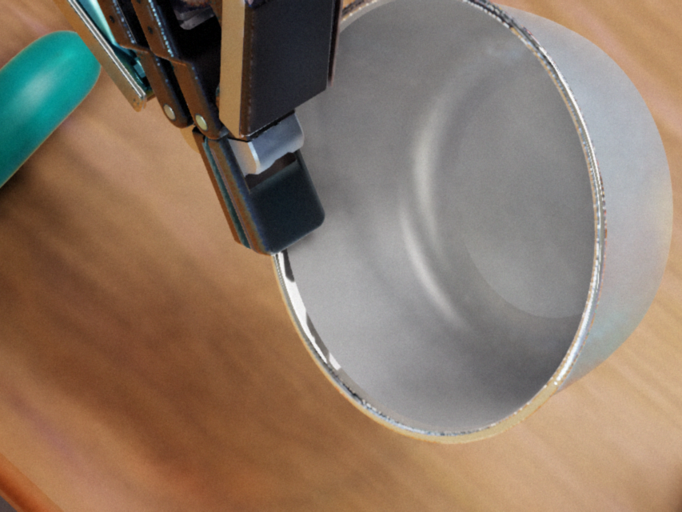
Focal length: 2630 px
> Which of these is closer to the viewer: the spot at pixel (309, 463) or the spot at pixel (237, 117)?
A. the spot at pixel (309, 463) B. the spot at pixel (237, 117)
B
> Estimate depth: the spot at pixel (664, 453).
A. 81 cm B. 167 cm
A
> Please determine how far apart the spot at pixel (198, 234) and the spot at pixel (664, 453) are.
A. 16 cm B. 4 cm C. 8 cm
A
> Looking at this photo, what's the depth of the spot at pixel (397, 201)?
A. 47 cm B. 74 cm
B
> For this image, is the spot at pixel (198, 234) less than 100 cm away from the camera?
A. Yes B. No
A
